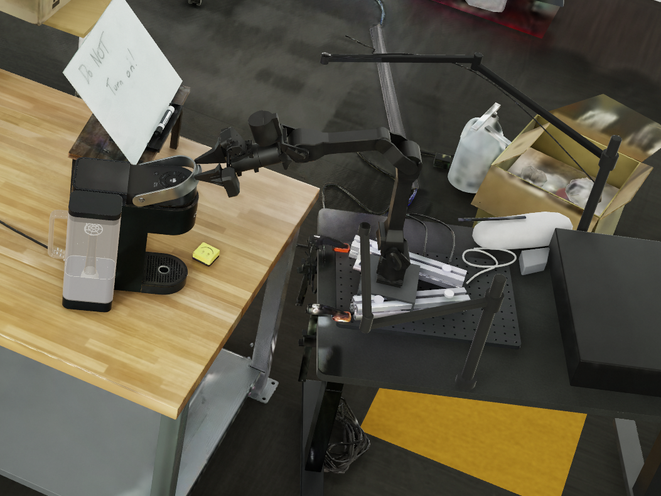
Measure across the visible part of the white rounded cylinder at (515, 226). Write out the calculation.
Real span ≈ 8.7 cm
Opposite edges: (514, 215), (517, 248)
Apparent span = √((517 − 514)² + (248 − 215)²) = 33 px
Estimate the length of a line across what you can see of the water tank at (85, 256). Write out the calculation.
Real span ≈ 16.2 cm
Opposite edges: (47, 253), (116, 260)
Apparent span = √((116 − 47)² + (260 − 253)²) = 69 px
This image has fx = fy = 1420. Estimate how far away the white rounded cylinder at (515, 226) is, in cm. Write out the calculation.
Distance = focal length × real span / apparent span = 1420 × 8.7 / 33 = 374.4 cm
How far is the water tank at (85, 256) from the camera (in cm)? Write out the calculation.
Distance = focal length × real span / apparent span = 1420 × 16.2 / 69 = 333.4 cm
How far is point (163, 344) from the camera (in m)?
3.337
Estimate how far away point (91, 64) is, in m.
3.478
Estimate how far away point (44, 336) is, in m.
3.306
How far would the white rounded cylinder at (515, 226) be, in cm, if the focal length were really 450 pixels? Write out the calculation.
Distance = focal length × real span / apparent span = 450 × 8.7 / 33 = 118.6 cm
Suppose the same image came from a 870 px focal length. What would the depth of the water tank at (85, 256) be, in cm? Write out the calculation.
Distance = focal length × real span / apparent span = 870 × 16.2 / 69 = 204.3 cm
